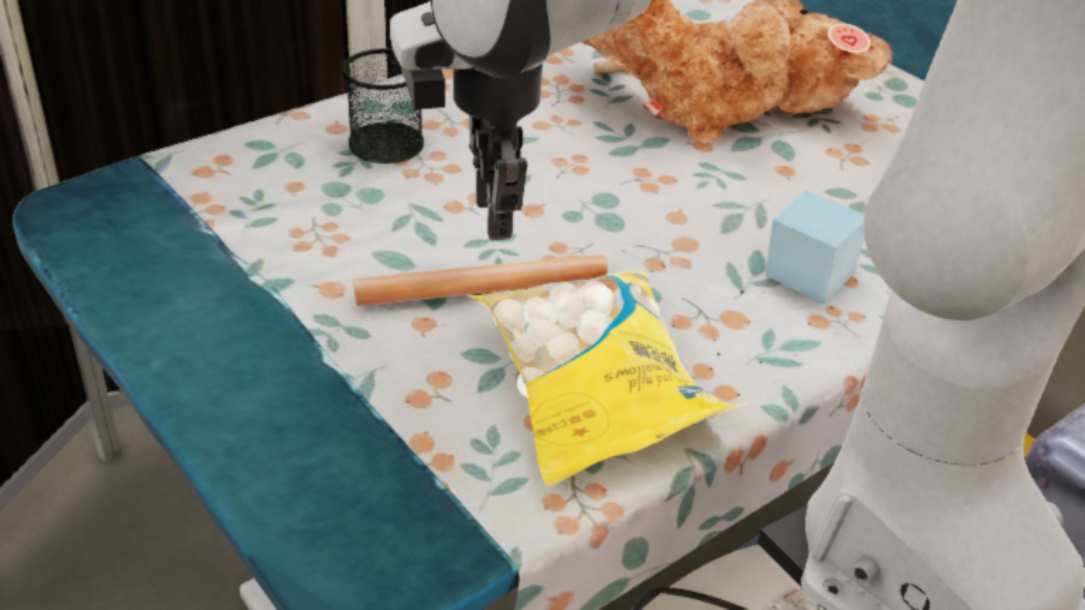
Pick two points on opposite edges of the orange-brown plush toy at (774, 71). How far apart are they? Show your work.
True size ≈ 29.4 cm
Edges: (626, 71), (882, 71)
Apparent size = 882 - 626 = 256 px
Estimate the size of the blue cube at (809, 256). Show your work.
True size ≈ 9.5 cm
Edges: (796, 290), (832, 200)
Apparent size = √((832 - 796)² + (290 - 200)²) = 97 px
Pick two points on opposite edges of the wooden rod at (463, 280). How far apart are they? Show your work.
True size ≈ 24.1 cm
Edges: (354, 292), (607, 265)
Apparent size = √((607 - 354)² + (292 - 265)²) = 254 px
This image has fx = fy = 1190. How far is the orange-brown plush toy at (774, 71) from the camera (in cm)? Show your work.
Distance from the camera = focal length × true size / apparent size = 1190 × 29.4 / 256 = 136.7 cm
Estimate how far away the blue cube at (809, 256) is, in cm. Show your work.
Distance from the camera = focal length × true size / apparent size = 1190 × 9.5 / 97 = 116.5 cm
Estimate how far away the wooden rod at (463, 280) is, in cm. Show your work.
Distance from the camera = focal length × true size / apparent size = 1190 × 24.1 / 254 = 112.9 cm
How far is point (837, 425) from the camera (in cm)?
109.7
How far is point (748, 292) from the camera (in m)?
1.161
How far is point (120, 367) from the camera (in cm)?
104.0
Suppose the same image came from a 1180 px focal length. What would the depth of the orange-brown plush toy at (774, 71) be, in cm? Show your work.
Distance from the camera = focal length × true size / apparent size = 1180 × 29.4 / 256 = 135.5 cm
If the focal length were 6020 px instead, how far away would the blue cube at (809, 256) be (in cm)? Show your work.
Distance from the camera = focal length × true size / apparent size = 6020 × 9.5 / 97 = 589.6 cm
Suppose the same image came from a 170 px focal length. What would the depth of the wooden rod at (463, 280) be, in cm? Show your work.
Distance from the camera = focal length × true size / apparent size = 170 × 24.1 / 254 = 16.1 cm
